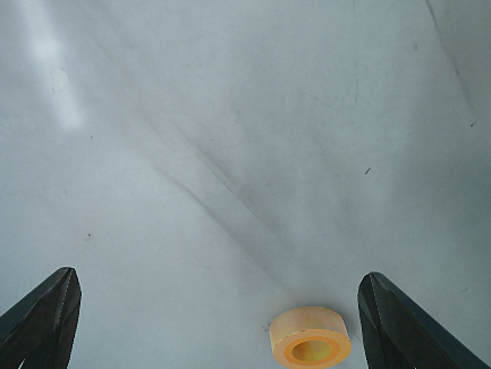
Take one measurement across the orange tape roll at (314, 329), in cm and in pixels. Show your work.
Physical span ≈ 4.9 cm
Edge pixels: (271, 344), (346, 333)
Span in pixels = √((346 − 271)² + (344 − 333)²) = 76 px
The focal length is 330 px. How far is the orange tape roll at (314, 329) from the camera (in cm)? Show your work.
Distance from the camera = focal length × physical span ÷ span in pixels = 330 × 4.9 ÷ 76 = 21.3 cm
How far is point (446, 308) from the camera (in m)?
0.216
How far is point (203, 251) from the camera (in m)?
0.190
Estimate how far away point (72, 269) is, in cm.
9.6
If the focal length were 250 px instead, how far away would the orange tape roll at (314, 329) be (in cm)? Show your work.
Distance from the camera = focal length × physical span ÷ span in pixels = 250 × 4.9 ÷ 76 = 16.1 cm
